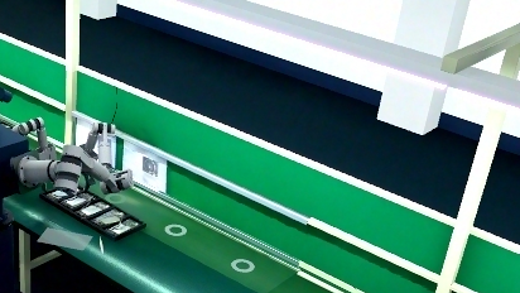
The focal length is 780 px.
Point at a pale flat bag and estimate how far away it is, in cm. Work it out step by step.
Location: (53, 235)
Opposite edges: (41, 234), (88, 243)
Size in the image = sqrt((88 - 41)**2 + (243 - 234)**2) = 48 px
Real size ~ 20.5 cm
Depth = focal length * real size / size in the image = 780 * 20.5 / 48 = 333.1 cm
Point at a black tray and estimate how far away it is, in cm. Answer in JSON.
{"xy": [101, 227], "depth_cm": 335.7}
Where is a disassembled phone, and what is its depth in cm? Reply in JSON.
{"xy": [118, 230], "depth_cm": 336.3}
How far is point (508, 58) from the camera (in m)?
2.401
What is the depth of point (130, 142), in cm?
365.4
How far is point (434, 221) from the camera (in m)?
2.781
